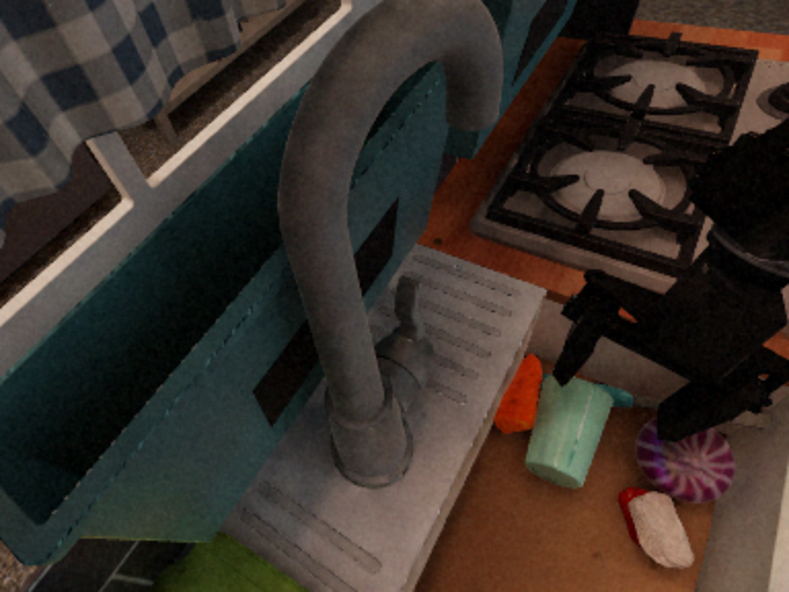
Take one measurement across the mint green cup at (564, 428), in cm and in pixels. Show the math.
Real size ~ 7.6 cm
Endpoints: (545, 480), (582, 380)
Size in the image = sqrt((582 - 545)**2 + (480 - 380)**2) = 107 px
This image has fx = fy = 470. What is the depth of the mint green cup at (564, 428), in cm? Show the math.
Depth = focal length * real size / size in the image = 470 * 7.6 / 107 = 33.4 cm
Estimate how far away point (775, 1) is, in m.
1.39
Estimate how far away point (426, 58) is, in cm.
11.9
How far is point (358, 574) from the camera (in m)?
0.25
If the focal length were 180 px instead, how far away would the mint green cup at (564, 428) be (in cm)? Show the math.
Depth = focal length * real size / size in the image = 180 * 7.6 / 107 = 12.8 cm
